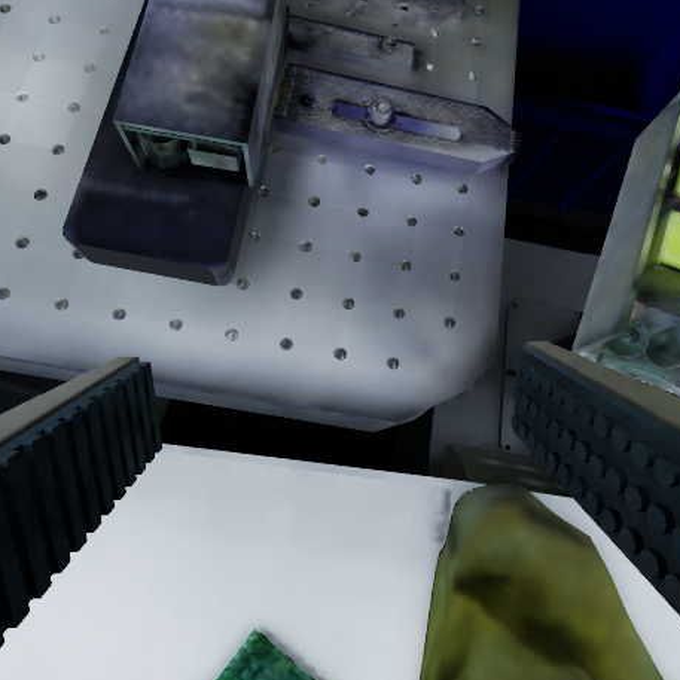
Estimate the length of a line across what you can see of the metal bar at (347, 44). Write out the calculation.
Actual size ≈ 6.9 cm
Opposite edges: (288, 31), (411, 59)
Apparent size = √((411 - 288)² + (59 - 31)²) = 126 px
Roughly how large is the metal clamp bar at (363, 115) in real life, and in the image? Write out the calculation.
Actual size ≈ 13.0 cm
Opposite edges: (278, 96), (520, 150)
Apparent size = √((520 - 278)² + (150 - 96)²) = 248 px
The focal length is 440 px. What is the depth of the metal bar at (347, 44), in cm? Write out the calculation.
Depth = focal length × actual size / apparent size = 440 × 6.9 / 126 = 24.1 cm
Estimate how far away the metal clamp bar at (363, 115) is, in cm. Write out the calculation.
Depth = focal length × actual size / apparent size = 440 × 13.0 / 248 = 23.1 cm
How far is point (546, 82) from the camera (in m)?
1.02
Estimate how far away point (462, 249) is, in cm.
22.8
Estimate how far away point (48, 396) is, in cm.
6.8
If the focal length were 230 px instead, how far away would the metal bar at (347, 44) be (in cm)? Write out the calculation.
Depth = focal length × actual size / apparent size = 230 × 6.9 / 126 = 12.6 cm
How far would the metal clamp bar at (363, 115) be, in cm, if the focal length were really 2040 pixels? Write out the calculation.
Depth = focal length × actual size / apparent size = 2040 × 13.0 / 248 = 106.9 cm
